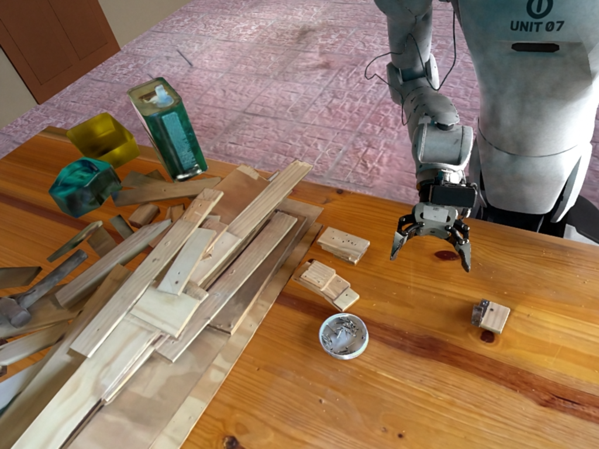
Which lies at the greater depth: the yellow tray seen at (101, 145) or the pale wooden block seen at (332, 235)?

yellow tray

The yellow tray seen at (101, 145) from the wooden board seen at (199, 273), distance? Answer in meters. Just the number.

0.774

Along the viewing direction, how far away is the metal angle bracket seen at (475, 317)? Answer in meters. Just the number.

0.801

From where the camera stands, is the wooden board seen at (199, 273) or the surface at (178, 192) closer?

wooden board seen at (199, 273)

whether the surface at (501, 69) is farther from the viewer than the green tin seen at (158, 120)

No.

So how far is the green tin seen at (158, 120) from the hammer seen at (12, 310)? Answer in meters. Just the number.

0.532

What is the depth value of the hammer seen at (12, 310)? Answer in meters. Just the number.

0.992

